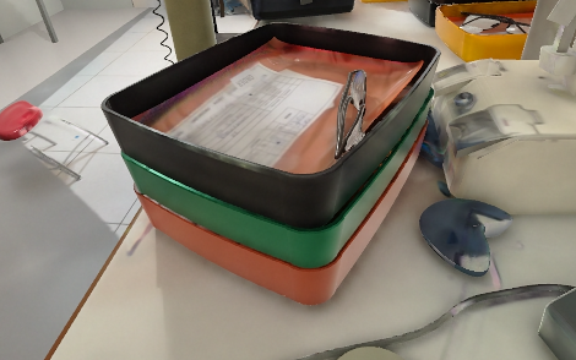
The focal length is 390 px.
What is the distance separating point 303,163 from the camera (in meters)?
0.259

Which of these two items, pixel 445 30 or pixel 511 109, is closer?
pixel 511 109

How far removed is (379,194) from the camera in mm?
272

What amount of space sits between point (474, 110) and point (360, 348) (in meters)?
0.231

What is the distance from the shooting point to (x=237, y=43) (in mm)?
368

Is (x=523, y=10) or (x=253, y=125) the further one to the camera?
(x=523, y=10)

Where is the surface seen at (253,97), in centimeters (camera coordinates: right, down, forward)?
(-3.1, -7.4, 33.9)

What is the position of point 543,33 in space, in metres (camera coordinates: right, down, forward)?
(0.286, -0.165, 0.429)

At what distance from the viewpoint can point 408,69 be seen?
340 millimetres

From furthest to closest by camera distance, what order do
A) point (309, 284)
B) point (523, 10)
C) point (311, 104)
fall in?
point (523, 10), point (311, 104), point (309, 284)

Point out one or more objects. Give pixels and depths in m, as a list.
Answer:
- glasses (359, 82): 0.306 m

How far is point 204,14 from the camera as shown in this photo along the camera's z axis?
4.281 ft

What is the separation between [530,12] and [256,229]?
2.355 feet

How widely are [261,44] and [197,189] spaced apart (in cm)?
21.5

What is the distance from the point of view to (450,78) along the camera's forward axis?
397 millimetres

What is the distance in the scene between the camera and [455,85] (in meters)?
0.382

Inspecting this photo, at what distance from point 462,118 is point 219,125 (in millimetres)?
208

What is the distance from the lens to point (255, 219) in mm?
222
